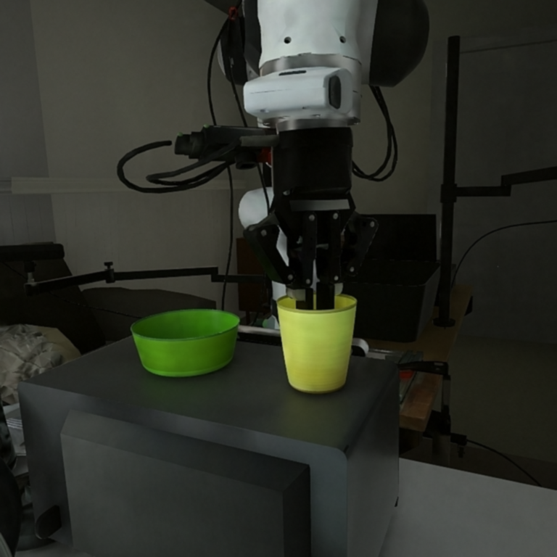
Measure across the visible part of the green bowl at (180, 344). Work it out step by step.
Actual size ~ 10.4 cm
Edge pixels: (136, 346), (236, 339)
Apparent size = sqrt((236 - 136)**2 + (346 - 339)**2) = 100 px
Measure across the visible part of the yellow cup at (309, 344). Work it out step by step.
Actual size ~ 6.5 cm
Edge pixels: (282, 345), (351, 343)
Apparent size = sqrt((351 - 282)**2 + (345 - 343)**2) = 69 px
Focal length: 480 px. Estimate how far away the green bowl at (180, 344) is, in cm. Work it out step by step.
Depth = focal length * actual size / apparent size = 480 * 10.4 / 100 = 49.9 cm
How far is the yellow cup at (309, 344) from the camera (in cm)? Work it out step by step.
Depth = focal length * actual size / apparent size = 480 * 6.5 / 69 = 45.2 cm
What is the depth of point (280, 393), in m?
0.455
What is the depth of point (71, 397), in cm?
47.1
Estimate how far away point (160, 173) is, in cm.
41.9
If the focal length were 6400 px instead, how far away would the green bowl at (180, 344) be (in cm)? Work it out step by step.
Depth = focal length * actual size / apparent size = 6400 * 10.4 / 100 = 665.6 cm
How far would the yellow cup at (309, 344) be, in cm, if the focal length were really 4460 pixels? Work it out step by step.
Depth = focal length * actual size / apparent size = 4460 * 6.5 / 69 = 420.1 cm
